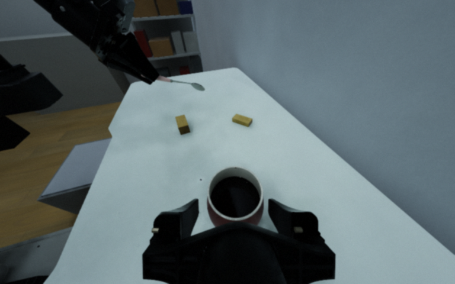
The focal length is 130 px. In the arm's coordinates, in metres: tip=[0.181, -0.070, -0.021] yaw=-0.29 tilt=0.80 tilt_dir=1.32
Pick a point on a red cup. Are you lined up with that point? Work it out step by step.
Red cup: at (229, 201)
Going straight down, the gripper lands at: (233, 208)
Error right in the image ≈ -0.006 m
Error up in the image ≈ 0.010 m
Image right, in the arm's axes = (cos(yaw), sin(yaw)) = (cos(-0.29), sin(-0.29)) = (0.958, -0.286)
Image up, in the arm's axes = (-sin(yaw), cos(yaw)) = (0.286, 0.958)
Move = error right × image right + error up × image up = -0.006 × (0.958, -0.286) + 0.010 × (0.286, 0.958) = (-0.003, 0.011) m
New position = tip + move = (0.181, -0.070) + (-0.003, 0.011) = (0.178, -0.059) m
Distance to move = √((-0.003)² + 0.011²) = 0.011 m
Lined up (within 0.02 m)? 0.011 < 0.02, so yes
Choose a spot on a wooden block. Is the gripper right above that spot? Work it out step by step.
Wooden block: at (236, 118)
Going straight down, the gripper lands at: (233, 208)
Error right in the image ≈ 0.017 m
Error up in the image ≈ 0.273 m
Image right, in the arm's axes = (cos(yaw), sin(yaw)) = (cos(-0.29), sin(-0.29)) = (0.958, -0.286)
Image up, in the arm's axes = (-sin(yaw), cos(yaw)) = (0.286, 0.958)
Move = error right × image right + error up × image up = 0.017 × (0.958, -0.286) + 0.273 × (0.286, 0.958) = (0.094, 0.257) m
New position = tip + move = (0.181, -0.070) + (0.094, 0.257) = (0.275, 0.187) m
Distance to move = √(0.094² + 0.257²) = 0.274 m
Lined up (within 0.02 m)? 0.274 ≥ 0.02, so no
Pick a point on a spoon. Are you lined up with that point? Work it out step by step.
Spoon: at (195, 86)
Going straight down, the gripper lands at: (233, 208)
Error right in the image ≈ -0.091 m
Error up in the image ≈ 0.281 m
Image right, in the arm's axes = (cos(yaw), sin(yaw)) = (cos(-0.29), sin(-0.29)) = (0.958, -0.286)
Image up, in the arm's axes = (-sin(yaw), cos(yaw)) = (0.286, 0.958)
Move = error right × image right + error up × image up = -0.091 × (0.958, -0.286) + 0.281 × (0.286, 0.958) = (-0.007, 0.295) m
New position = tip + move = (0.181, -0.070) + (-0.007, 0.295) = (0.174, 0.225) m
Distance to move = √((-0.007)² + 0.295²) = 0.295 m
Lined up (within 0.02 m)? 0.295 ≥ 0.02, so no
